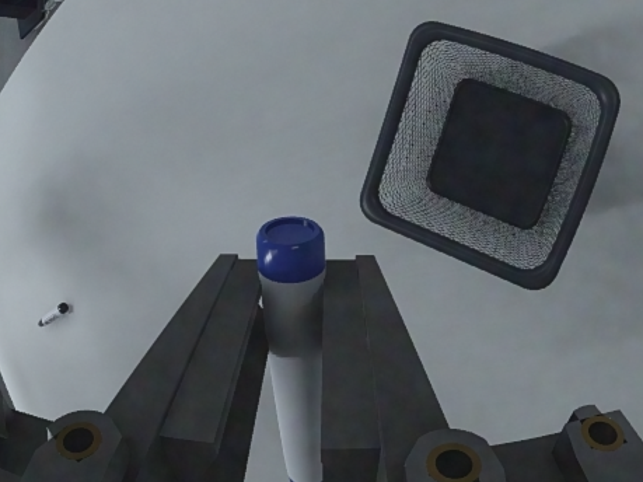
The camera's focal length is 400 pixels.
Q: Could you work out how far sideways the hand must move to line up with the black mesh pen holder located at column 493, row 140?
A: 100 mm to the right
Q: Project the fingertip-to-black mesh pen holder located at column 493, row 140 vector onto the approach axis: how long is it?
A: approximately 125 mm
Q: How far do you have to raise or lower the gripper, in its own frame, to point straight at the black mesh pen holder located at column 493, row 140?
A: 22 mm up
